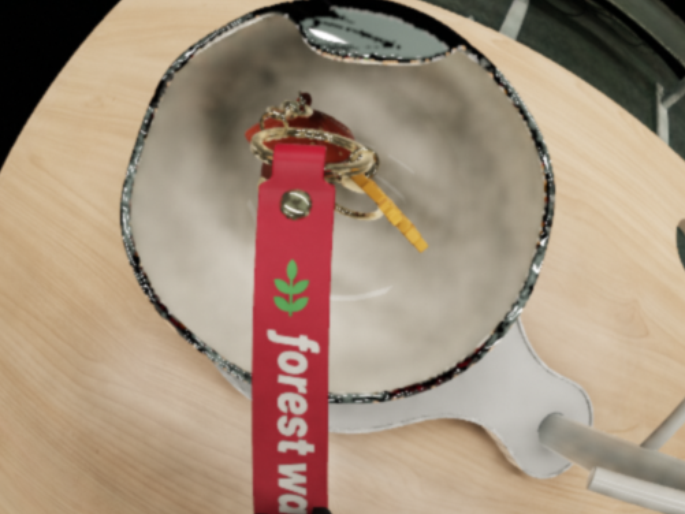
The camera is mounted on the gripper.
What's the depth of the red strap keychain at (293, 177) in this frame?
70 mm.
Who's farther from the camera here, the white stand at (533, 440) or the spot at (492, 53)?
The spot at (492, 53).
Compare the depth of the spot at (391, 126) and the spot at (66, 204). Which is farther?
The spot at (66, 204).
